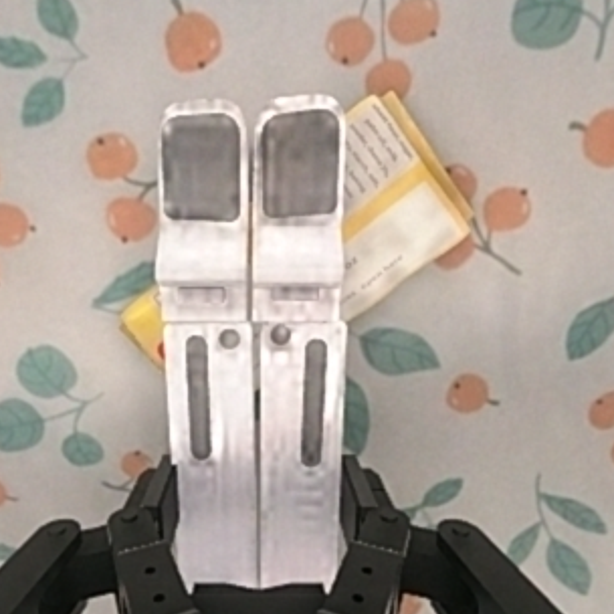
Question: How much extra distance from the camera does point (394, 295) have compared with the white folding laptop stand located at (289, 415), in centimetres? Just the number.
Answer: 8.6

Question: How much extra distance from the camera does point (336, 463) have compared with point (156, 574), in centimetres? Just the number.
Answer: 6.7

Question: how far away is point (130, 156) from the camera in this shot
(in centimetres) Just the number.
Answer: 22.0

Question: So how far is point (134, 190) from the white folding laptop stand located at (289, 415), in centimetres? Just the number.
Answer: 13.7

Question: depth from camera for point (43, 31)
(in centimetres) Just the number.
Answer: 20.9

